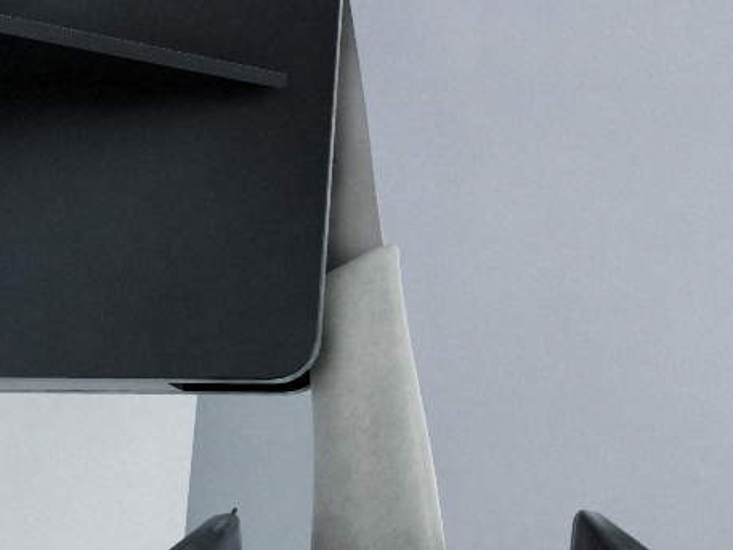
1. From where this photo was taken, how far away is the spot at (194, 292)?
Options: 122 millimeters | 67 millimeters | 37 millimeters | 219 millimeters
122 millimeters
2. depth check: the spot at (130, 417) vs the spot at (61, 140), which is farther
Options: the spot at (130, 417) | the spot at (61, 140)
the spot at (130, 417)
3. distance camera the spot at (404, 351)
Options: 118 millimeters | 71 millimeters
118 millimeters
